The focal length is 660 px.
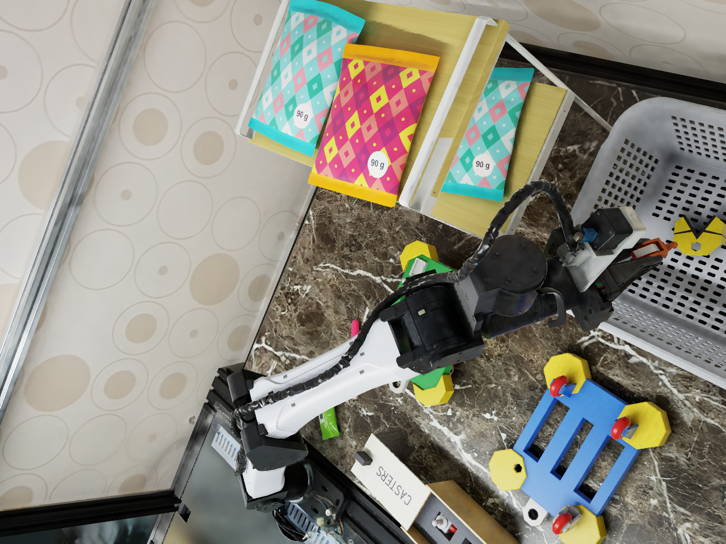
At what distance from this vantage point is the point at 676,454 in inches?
30.78

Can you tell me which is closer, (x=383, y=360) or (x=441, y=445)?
(x=383, y=360)

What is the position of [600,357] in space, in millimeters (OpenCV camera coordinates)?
(306, 111, 855)

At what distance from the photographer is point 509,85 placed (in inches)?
31.05

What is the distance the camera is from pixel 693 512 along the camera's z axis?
0.761 meters

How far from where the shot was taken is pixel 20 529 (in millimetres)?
1111

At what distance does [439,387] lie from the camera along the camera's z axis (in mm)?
929

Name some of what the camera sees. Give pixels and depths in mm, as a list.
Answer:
- magenta candy bag (392,85): 676 mm
- light grey plastic basket (653,131): 792 mm
- blue dolly (561,379): 823 mm
- yellow octagonal block (424,396): 943 mm
- teal candy bag (309,54): 749 mm
- box (401,495): 933 mm

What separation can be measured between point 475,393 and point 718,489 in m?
0.327

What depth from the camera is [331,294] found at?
46.00 inches

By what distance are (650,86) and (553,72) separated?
138 mm

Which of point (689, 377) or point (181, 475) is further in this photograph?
point (181, 475)

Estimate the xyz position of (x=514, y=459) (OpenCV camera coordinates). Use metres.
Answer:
(0.202, 0.250, 0.882)

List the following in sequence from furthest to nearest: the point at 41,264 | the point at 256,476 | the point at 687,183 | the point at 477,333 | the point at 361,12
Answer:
the point at 41,264 → the point at 256,476 → the point at 687,183 → the point at 361,12 → the point at 477,333

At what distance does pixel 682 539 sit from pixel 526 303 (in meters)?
0.380

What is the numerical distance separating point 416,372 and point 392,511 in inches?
13.46

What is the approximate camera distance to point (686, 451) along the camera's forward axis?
30.54 inches

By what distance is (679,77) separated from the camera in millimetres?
865
